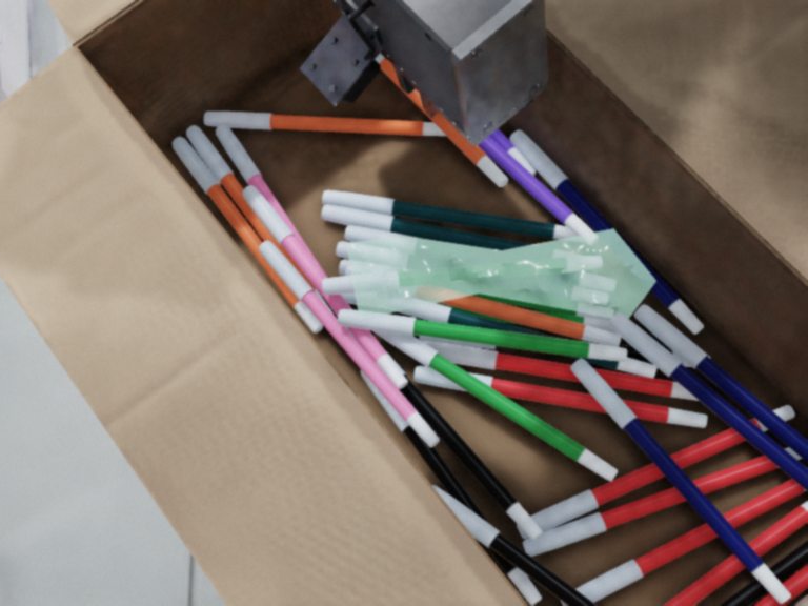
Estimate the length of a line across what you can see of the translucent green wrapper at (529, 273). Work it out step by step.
True size ≈ 15.3 cm
Edges: (351, 274), (650, 273)
Apparent size = √((650 - 351)² + (274 - 273)²) = 299 px
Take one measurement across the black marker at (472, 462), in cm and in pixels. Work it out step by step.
True size ≈ 10.1 cm
Edges: (405, 386), (538, 537)
Apparent size = √((538 - 405)² + (537 - 386)²) = 201 px
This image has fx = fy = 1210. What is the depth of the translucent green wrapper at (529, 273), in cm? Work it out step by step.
Distance from the camera = focal length × true size / apparent size = 1210 × 15.3 / 299 = 61.9 cm
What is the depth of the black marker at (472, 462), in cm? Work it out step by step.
Distance from the camera = focal length × true size / apparent size = 1210 × 10.1 / 201 = 60.8 cm
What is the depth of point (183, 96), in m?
0.682
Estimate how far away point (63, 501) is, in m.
1.163
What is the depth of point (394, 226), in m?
0.659
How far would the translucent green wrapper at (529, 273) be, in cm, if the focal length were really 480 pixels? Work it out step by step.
Distance from the camera = focal length × true size / apparent size = 480 × 15.3 / 299 = 24.6 cm
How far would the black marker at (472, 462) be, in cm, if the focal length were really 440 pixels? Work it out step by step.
Distance from the camera = focal length × true size / apparent size = 440 × 10.1 / 201 = 22.1 cm
